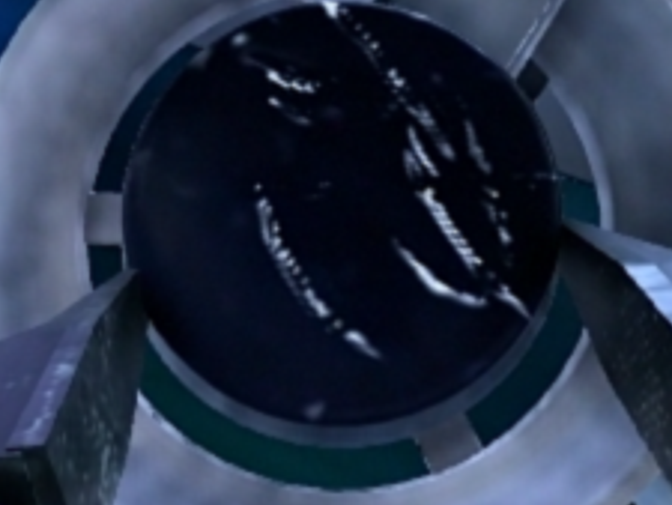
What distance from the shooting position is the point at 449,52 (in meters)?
0.136

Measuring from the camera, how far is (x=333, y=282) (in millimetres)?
127

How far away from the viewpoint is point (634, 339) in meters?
0.101

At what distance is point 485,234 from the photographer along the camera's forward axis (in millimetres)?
129

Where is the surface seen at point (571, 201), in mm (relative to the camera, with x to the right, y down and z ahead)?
(182, -39, 622)

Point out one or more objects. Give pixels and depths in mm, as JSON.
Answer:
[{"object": "lid fitting", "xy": [306, 186], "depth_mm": 131}]

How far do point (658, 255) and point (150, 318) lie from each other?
7.8cm

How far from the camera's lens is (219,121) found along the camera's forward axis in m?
0.134

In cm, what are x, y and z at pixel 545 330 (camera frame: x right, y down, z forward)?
(14.9, 5.6, 56.7)

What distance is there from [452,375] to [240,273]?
0.038 m

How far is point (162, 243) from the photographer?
0.425 ft

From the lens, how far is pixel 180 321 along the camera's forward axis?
0.416 ft

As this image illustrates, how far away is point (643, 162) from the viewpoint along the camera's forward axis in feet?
0.468
